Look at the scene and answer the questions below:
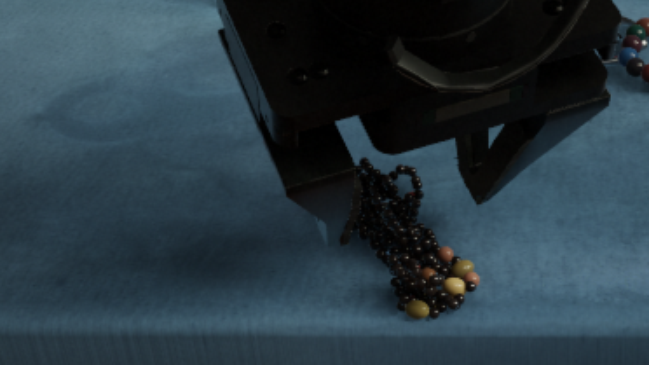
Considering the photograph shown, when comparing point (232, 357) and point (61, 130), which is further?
point (61, 130)

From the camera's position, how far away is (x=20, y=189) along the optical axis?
20.79 inches

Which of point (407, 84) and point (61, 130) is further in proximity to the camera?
point (61, 130)

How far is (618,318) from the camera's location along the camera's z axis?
0.42 metres

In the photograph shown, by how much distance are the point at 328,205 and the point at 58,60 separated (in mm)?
275

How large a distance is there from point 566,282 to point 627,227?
38 millimetres

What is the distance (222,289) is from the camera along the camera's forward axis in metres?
0.46

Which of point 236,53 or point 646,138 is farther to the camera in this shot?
point 646,138

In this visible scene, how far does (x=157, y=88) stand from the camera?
59.4 centimetres

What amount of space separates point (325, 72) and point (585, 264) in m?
0.14

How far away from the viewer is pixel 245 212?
1.631 ft

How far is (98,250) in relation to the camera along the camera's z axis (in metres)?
0.48

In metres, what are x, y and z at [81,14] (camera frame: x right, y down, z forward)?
(-0.124, -0.085, 0.674)

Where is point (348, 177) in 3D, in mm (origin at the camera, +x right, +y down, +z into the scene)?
(7, -1, 377)

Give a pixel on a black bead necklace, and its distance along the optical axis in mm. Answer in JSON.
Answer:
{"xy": [417, 289], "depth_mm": 438}

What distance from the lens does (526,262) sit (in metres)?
0.45

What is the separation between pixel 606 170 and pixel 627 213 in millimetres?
30

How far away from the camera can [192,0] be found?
0.68 meters
